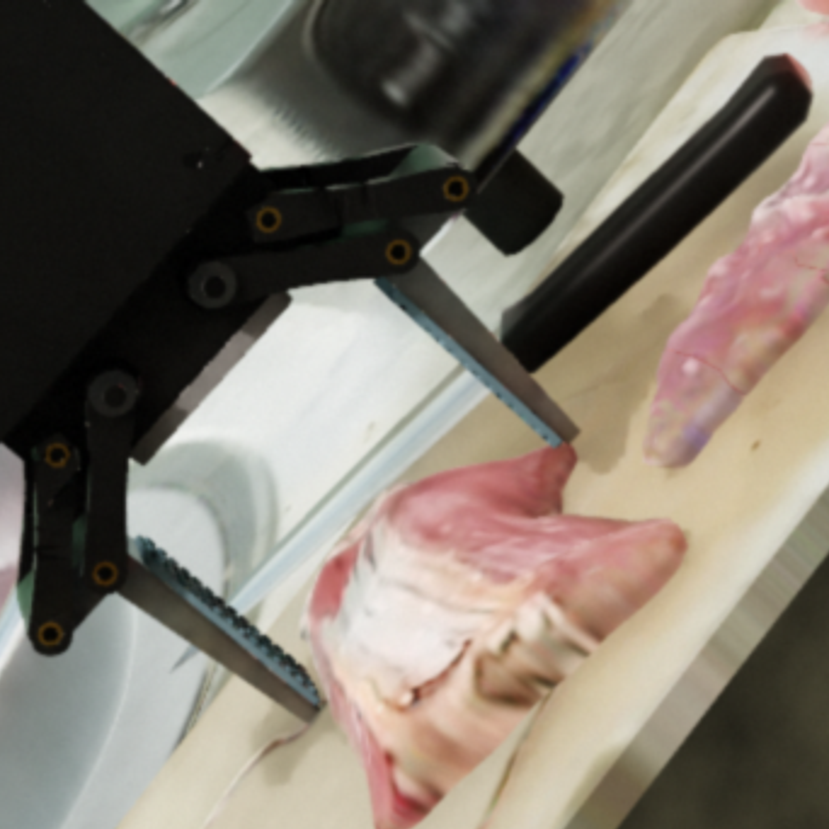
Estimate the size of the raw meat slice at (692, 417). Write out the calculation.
Physical size ≈ 2.6 cm
Edges: (679, 470), (706, 363)
Size in pixels = sqrt((706 - 679)^2 + (470 - 363)^2) = 110 px
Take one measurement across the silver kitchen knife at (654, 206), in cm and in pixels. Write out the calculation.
Physical size ≈ 1.9 cm
Edges: (637, 189), (683, 237)
Size in pixels = sqrt((683 - 637)^2 + (237 - 189)^2) = 66 px
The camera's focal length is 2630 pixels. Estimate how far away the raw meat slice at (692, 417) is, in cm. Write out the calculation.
Depth = focal length * physical size / size in pixels = 2630 * 2.6 / 110 = 62.2 cm
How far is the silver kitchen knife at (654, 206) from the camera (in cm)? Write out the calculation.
Depth = focal length * physical size / size in pixels = 2630 * 1.9 / 66 = 75.7 cm
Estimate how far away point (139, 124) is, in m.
0.604
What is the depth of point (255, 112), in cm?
76.5
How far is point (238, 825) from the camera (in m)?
0.698
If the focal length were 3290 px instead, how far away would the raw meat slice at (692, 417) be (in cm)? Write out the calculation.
Depth = focal length * physical size / size in pixels = 3290 * 2.6 / 110 = 77.8 cm
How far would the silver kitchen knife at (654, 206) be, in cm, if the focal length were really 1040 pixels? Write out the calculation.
Depth = focal length * physical size / size in pixels = 1040 * 1.9 / 66 = 29.9 cm
